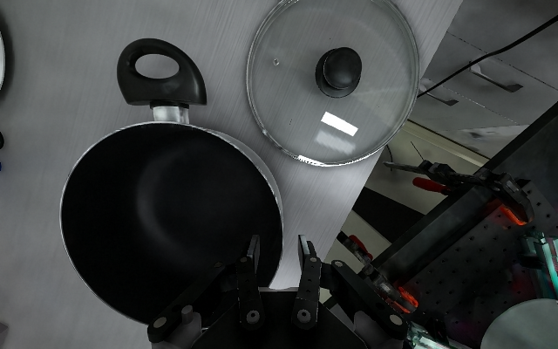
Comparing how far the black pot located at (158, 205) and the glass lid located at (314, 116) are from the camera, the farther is the black pot.
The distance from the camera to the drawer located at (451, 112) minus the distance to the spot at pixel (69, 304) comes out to 47.1 cm.
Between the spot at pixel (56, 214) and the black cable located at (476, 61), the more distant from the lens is the black cable located at (476, 61).
